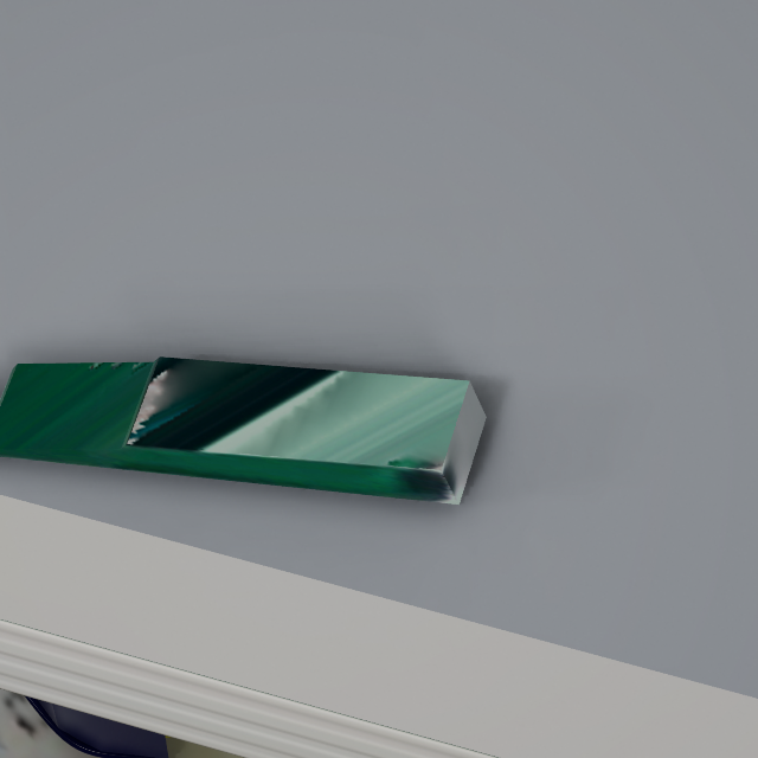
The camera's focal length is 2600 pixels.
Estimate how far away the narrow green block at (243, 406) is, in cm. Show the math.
Physical size ~ 2.4 cm
Endpoints: (235, 481), (248, 363)
Size in the image = sqrt((248 - 235)**2 + (481 - 363)**2) = 119 px
Depth = focal length * physical size / size in the image = 2600 * 2.4 / 119 = 52.4 cm
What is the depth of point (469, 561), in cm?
51.3
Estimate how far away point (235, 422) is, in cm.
51.4
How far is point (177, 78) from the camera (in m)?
0.565
